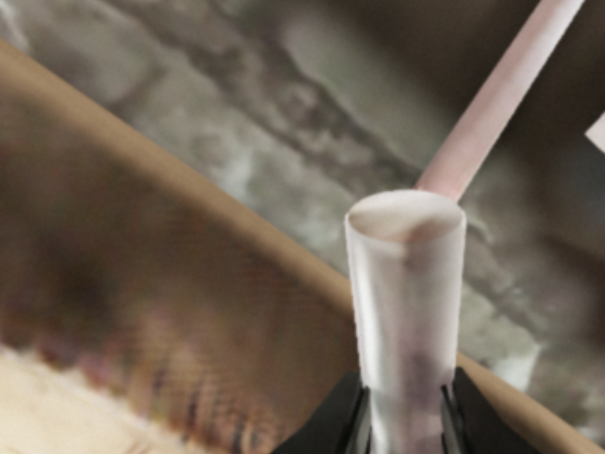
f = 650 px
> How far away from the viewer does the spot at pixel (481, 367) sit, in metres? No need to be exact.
0.39 metres.
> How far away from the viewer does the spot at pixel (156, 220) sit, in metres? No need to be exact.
0.31 metres.
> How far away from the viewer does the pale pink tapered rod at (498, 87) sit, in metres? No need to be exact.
0.29 metres.
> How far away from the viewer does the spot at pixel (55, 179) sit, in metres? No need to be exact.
0.29 metres.
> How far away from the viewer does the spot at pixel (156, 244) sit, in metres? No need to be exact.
0.30 metres.
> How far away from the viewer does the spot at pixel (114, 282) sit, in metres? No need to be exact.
0.27 metres.
